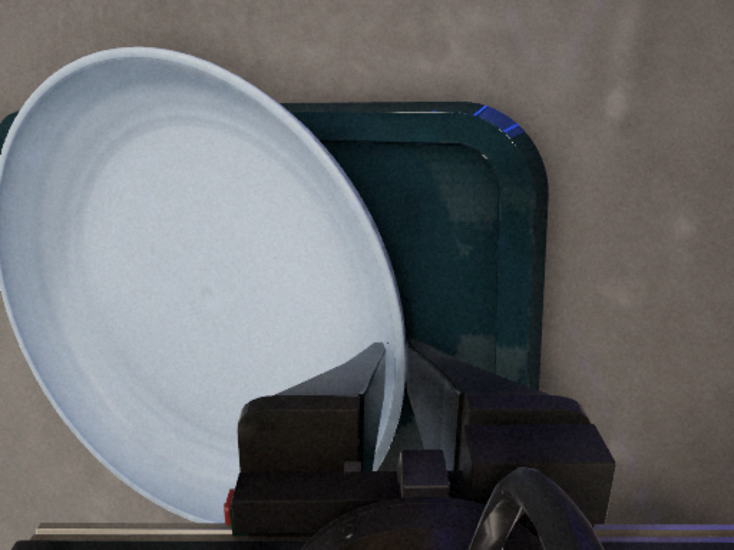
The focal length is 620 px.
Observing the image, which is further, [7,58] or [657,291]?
[7,58]

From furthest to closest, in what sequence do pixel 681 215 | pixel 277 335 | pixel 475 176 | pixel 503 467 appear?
pixel 277 335
pixel 475 176
pixel 681 215
pixel 503 467

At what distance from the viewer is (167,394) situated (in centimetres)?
29.1

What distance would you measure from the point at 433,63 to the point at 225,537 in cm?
14.9

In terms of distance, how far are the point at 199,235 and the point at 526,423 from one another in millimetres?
162

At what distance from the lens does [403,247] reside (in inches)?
8.60

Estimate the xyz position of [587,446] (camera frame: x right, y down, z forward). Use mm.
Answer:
(46, 36, 129)

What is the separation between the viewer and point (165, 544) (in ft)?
0.435

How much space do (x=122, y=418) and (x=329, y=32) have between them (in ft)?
0.670

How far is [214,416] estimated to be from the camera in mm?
282

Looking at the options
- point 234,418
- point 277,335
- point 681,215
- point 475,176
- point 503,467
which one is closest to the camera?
point 503,467

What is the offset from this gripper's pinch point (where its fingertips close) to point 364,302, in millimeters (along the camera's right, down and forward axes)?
(-11, -16, 11)

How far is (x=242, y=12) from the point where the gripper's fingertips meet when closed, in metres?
0.133

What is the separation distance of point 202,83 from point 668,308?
170 millimetres

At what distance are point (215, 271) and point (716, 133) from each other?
0.598ft

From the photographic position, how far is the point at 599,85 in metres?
0.176

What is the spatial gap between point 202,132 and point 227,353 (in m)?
0.093

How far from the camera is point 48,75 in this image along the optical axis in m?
0.283

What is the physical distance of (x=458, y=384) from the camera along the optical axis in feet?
0.496

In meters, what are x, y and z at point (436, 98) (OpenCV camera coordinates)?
(0.022, -0.057, 0.200)

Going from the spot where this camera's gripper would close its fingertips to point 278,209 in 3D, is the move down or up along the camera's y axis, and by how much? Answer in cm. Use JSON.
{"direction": "up", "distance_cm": 5.0}

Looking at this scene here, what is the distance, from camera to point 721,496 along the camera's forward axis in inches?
7.85

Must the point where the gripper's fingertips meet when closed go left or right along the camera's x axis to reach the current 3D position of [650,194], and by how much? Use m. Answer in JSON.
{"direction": "right", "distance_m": 0.072}

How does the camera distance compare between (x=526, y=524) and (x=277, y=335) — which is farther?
(x=277, y=335)

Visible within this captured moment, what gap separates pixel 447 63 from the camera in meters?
0.194

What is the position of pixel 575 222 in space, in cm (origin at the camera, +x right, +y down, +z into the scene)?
(6.5, -1.6, 19.2)
